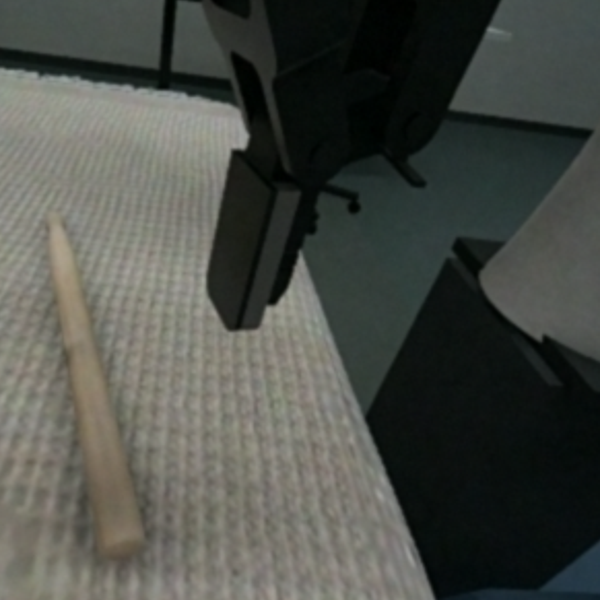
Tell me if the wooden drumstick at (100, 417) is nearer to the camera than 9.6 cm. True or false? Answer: false
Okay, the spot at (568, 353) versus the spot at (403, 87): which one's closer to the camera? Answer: Should be the spot at (403, 87).
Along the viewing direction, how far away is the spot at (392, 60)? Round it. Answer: Maybe 11 cm.
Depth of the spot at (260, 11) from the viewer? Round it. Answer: Close to 7 cm.
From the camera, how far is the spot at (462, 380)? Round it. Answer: Looks like 38 cm.
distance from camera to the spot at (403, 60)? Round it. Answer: The depth is 9 cm.
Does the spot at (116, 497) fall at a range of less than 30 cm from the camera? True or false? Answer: true
